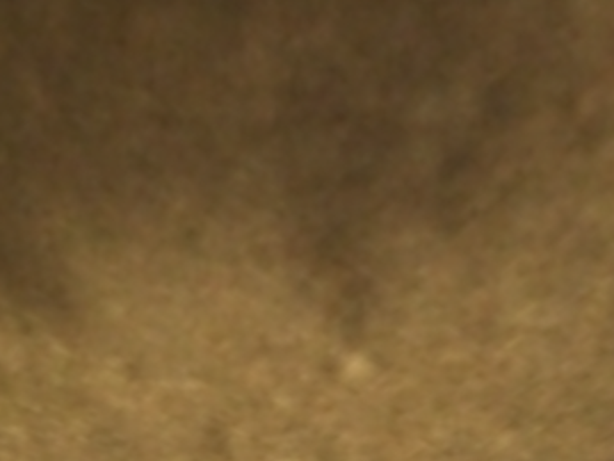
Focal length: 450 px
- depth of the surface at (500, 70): 4.2 in.
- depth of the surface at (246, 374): 5.4 in.
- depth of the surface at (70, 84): 3.6 in.
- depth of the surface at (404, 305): 5.2 in.
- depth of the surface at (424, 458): 6.5 in.
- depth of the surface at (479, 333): 5.6 in.
